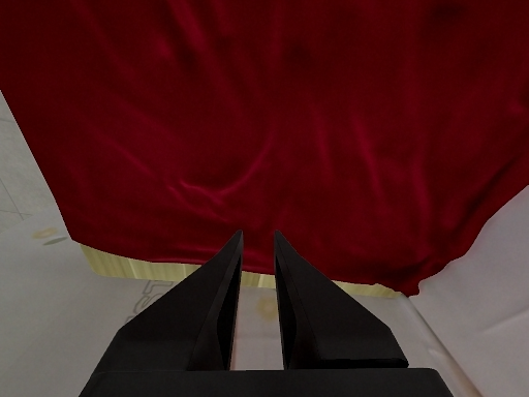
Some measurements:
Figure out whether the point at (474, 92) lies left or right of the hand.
right
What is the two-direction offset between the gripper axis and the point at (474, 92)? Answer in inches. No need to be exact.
right 9 inches, then up 3 inches
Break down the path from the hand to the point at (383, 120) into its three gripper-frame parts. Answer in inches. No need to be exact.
right 6 inches, then up 2 inches, then forward 5 inches
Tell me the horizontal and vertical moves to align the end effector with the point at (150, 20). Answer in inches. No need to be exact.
left 4 inches, then up 5 inches
